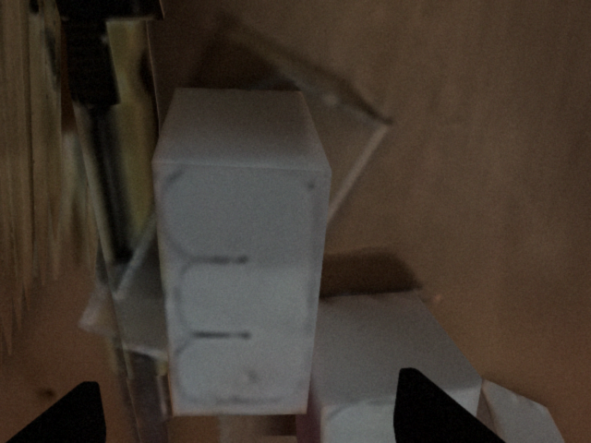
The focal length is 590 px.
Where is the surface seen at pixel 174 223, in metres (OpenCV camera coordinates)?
(-0.028, 0.001, 0.138)

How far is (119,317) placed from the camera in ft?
0.655

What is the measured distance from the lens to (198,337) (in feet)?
0.503

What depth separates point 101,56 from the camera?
156 millimetres

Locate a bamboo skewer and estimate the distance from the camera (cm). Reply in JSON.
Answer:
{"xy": [35, 51], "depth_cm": 16.4}

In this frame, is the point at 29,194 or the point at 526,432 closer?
the point at 29,194

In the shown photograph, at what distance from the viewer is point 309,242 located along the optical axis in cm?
14.2

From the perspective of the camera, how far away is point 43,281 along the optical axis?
20.0cm

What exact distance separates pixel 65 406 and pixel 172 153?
60 millimetres

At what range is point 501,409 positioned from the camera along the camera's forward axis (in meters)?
0.225

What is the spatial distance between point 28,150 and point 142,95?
4.2cm

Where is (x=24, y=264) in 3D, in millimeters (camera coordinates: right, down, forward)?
(-87, 14, 190)

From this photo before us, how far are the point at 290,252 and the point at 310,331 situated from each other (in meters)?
0.025

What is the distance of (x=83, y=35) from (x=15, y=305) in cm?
9.7

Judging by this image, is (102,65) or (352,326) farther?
(352,326)

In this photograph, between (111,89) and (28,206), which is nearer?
(111,89)

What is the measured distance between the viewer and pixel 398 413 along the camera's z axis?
111mm

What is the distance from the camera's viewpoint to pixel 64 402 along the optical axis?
9.8cm
